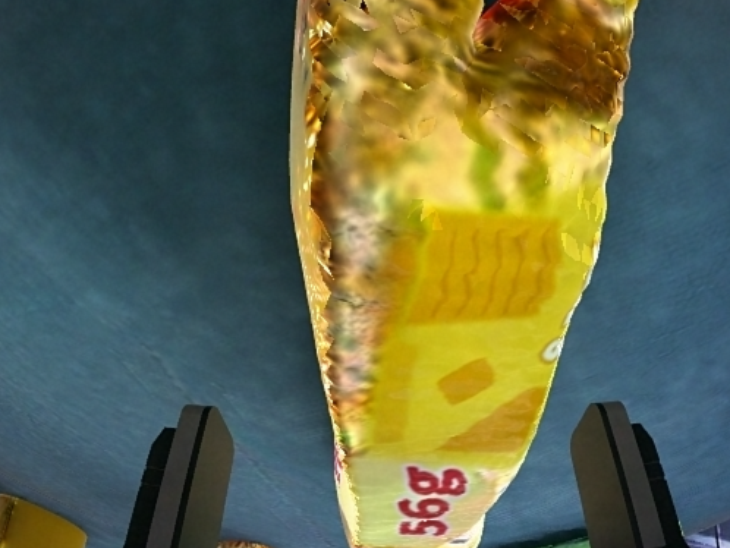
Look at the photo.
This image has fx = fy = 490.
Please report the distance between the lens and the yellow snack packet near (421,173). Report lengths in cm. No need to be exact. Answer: It's about 5 cm away.
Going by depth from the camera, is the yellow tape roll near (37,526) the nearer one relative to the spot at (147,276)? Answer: no
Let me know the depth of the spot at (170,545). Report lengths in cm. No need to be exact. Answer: Depth: 8 cm.
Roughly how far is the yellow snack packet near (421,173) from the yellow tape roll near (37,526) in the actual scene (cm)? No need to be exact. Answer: I get 43 cm.
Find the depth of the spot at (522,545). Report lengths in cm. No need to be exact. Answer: Around 30 cm.
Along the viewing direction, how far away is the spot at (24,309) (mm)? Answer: It's about 149 mm away.
